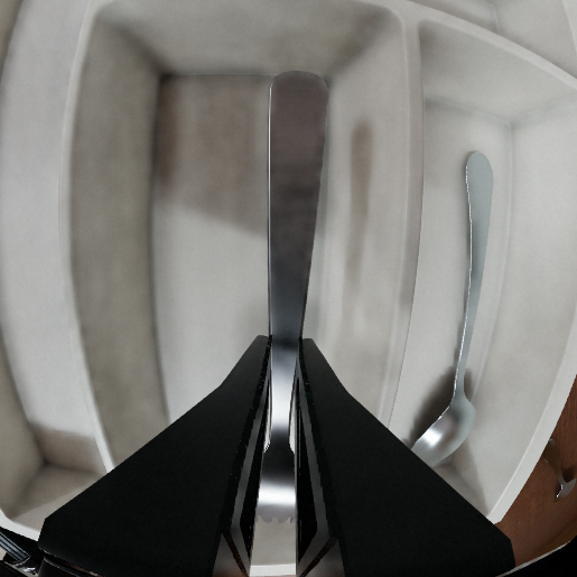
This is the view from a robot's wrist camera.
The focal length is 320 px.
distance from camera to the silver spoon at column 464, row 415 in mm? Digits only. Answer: 145
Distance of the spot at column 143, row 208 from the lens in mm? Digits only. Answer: 115
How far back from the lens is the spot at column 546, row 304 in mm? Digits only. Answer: 121
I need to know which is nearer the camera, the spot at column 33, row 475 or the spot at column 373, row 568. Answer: spot at column 373, row 568
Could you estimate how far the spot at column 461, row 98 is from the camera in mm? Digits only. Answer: 115
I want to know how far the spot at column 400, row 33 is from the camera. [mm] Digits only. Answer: 72
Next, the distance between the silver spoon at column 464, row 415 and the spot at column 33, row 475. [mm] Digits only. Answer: 265
